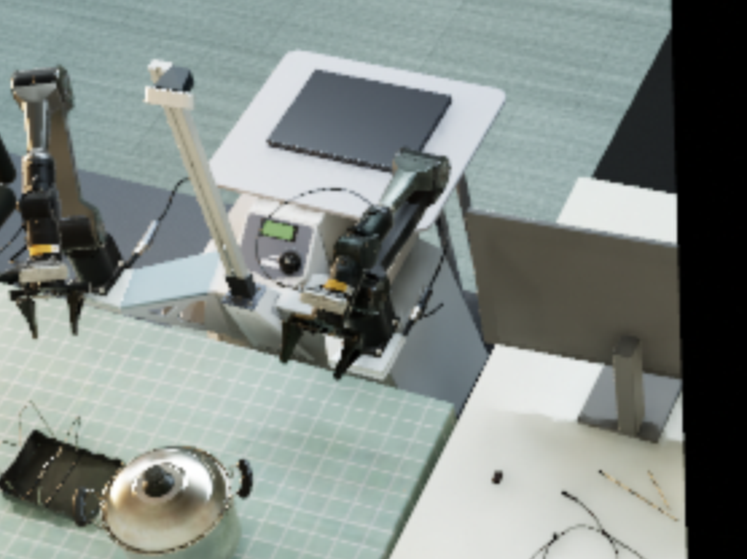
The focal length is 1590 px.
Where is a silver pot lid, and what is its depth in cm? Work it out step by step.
Pixel: (157, 506)
Endpoints: (104, 499), (227, 499)
Apparent size = 227 − 104 = 123 px
Actual size ≈ 20.6 cm
Depth = focal length × actual size ÷ apparent size = 1590 × 20.6 ÷ 123 = 266.3 cm
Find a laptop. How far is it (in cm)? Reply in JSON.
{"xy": [364, 138], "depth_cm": 321.7}
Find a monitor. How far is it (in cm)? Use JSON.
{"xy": [605, 291], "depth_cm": 258.6}
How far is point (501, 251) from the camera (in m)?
2.610
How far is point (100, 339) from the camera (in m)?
3.099
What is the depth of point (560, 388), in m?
2.886
